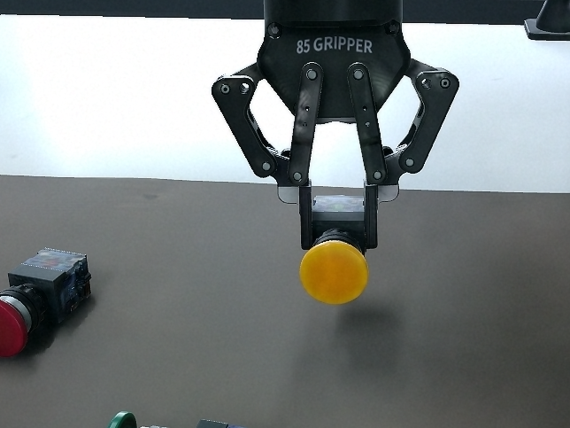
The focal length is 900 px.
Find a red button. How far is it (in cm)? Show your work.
Position in the image: (39, 297)
Opposite edges: (15, 267), (55, 322)
Apparent size = √((55 − 15)² + (322 − 267)²) = 68 px
True size ≈ 4.1 cm
Distance = focal length × true size / apparent size = 900 × 4.1 / 68 = 54.3 cm
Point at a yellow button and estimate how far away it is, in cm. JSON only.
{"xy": [334, 255], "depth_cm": 48.2}
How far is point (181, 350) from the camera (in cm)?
52.9
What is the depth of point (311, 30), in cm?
47.9
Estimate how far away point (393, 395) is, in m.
0.493
